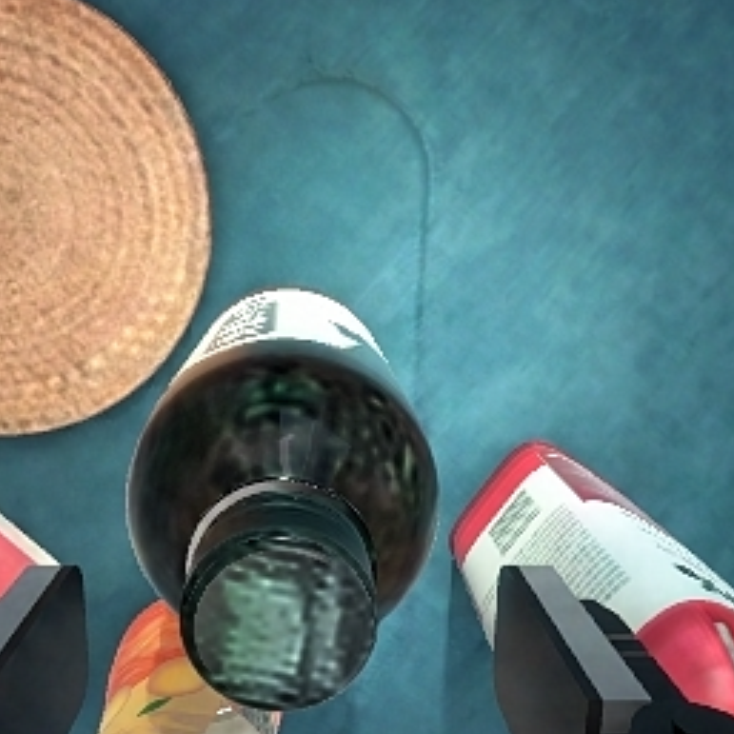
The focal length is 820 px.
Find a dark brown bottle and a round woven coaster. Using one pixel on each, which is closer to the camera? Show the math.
Dark brown bottle: pixel (312, 412), depth: about 14.5 cm
Round woven coaster: pixel (38, 278), depth: about 28.8 cm
Compare the depths: 14.5 < 28.8
Closer: dark brown bottle
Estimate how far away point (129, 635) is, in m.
0.302
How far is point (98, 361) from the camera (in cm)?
29.5
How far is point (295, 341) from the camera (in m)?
0.167
